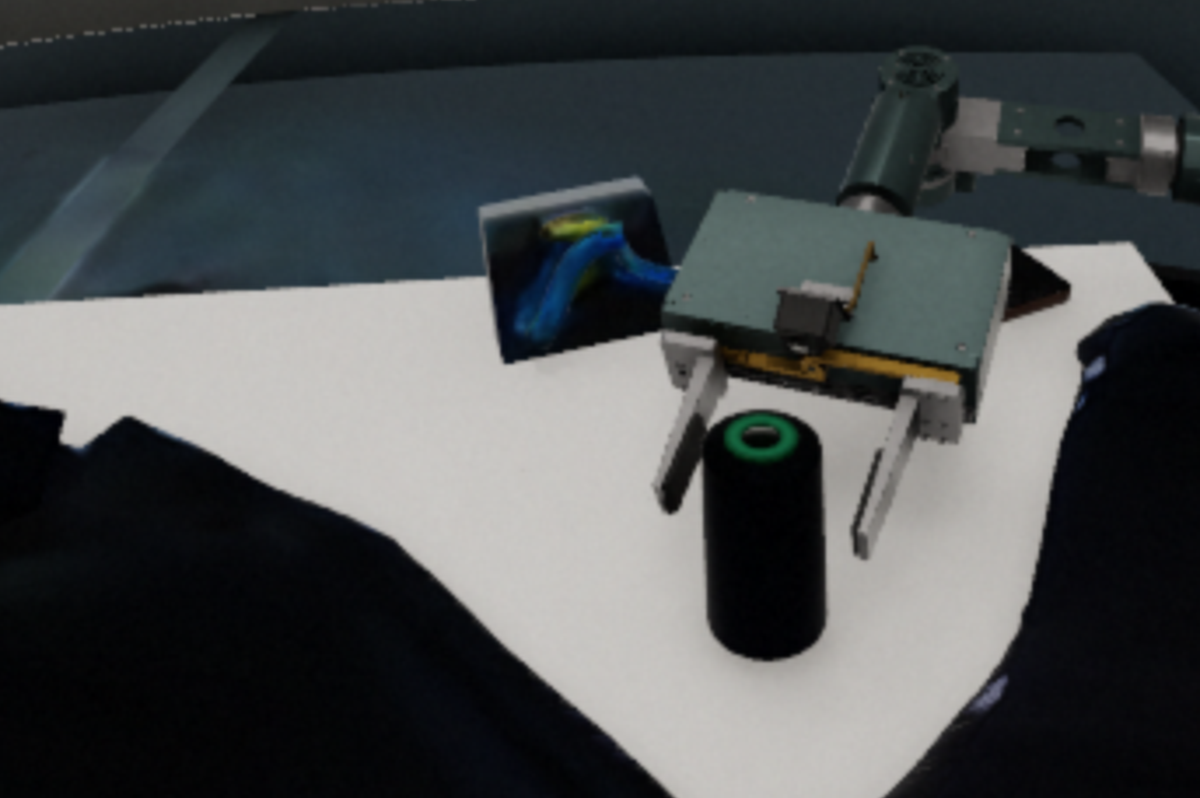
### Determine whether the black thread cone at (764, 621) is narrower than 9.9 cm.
yes

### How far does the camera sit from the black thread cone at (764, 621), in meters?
Roughly 0.474 m from the viewpoint.

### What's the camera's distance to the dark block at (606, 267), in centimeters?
Close to 71.3 cm.

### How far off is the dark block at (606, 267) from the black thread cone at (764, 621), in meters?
Best guess: 0.301 m.

